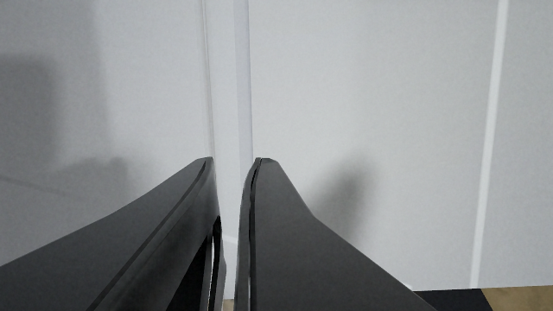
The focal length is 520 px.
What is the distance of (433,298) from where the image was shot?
36.6 cm

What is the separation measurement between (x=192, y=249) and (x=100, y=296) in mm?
29

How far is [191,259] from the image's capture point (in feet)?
0.24

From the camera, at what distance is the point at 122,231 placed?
60mm

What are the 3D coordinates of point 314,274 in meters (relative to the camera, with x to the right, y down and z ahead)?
(0.004, 0.011, 0.049)

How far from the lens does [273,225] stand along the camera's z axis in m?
0.06

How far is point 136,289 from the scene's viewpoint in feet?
0.16

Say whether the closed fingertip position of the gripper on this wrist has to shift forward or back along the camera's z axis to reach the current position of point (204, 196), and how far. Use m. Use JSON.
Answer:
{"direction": "back", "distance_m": 0.020}

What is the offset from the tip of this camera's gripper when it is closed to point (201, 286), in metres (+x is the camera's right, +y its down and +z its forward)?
(-0.004, 0.016, -0.012)

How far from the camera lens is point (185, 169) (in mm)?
91

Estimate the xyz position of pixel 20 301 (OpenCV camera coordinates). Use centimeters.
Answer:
(-2.1, 1.2, 4.4)

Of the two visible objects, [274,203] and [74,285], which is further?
[274,203]

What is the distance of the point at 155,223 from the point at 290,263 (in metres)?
0.02

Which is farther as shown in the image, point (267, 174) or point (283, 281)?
point (267, 174)

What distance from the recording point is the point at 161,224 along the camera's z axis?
63mm

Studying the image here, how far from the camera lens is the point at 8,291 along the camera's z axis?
0.05 metres

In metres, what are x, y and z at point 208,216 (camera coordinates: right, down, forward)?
(-0.011, 0.010, 0.085)

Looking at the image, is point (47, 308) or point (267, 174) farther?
point (267, 174)

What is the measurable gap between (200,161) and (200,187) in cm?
1.9

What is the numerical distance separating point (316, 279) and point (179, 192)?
0.03 meters

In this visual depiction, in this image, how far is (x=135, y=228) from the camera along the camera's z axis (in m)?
0.06

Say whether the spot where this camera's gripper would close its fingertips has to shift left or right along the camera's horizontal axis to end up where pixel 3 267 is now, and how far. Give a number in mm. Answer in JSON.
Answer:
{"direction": "left", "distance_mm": 18}

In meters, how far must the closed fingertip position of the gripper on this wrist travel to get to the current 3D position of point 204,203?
0.02
